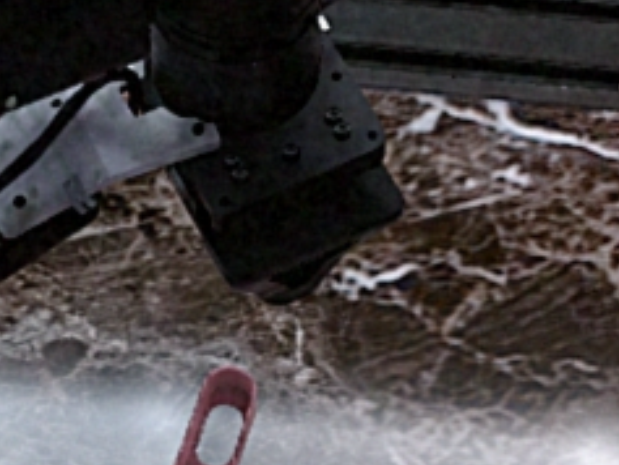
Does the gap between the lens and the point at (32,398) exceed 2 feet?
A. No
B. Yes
B
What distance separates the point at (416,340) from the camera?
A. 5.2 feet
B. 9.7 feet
A
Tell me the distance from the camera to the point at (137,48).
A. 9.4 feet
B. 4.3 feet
B
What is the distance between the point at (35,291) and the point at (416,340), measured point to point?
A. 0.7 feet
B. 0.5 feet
B
